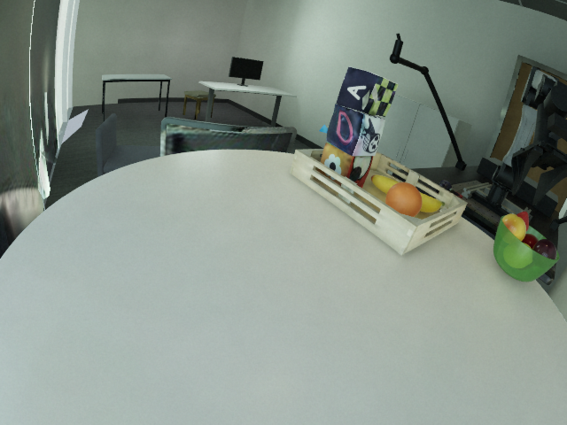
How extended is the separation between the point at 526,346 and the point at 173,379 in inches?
17.78

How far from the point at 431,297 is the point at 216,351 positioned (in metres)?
0.290

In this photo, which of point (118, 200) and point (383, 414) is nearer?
point (383, 414)

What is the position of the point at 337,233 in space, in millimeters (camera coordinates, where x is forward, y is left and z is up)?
(446, -85, -33)

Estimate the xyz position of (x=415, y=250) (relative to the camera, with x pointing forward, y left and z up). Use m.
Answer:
(0.450, -0.224, -0.064)

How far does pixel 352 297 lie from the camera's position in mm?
326

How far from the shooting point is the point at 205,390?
0.196m

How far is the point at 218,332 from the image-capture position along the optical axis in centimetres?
24.9

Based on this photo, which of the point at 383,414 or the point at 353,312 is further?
the point at 353,312

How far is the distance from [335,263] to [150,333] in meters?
0.246

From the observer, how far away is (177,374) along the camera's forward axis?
0.658 feet

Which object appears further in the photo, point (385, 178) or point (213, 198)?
point (385, 178)

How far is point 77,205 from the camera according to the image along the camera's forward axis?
0.356 metres

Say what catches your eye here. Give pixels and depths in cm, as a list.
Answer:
- patterned soft toy block (363, 131): 50.9 cm
- green bowl (514, 255): 39.1 cm
- wooden box (364, 205): 47.3 cm

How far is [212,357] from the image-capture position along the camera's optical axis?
8.83 inches

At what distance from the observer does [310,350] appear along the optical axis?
25.2cm

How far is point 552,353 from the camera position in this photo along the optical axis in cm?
26.6

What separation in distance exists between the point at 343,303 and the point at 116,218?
31.9 centimetres
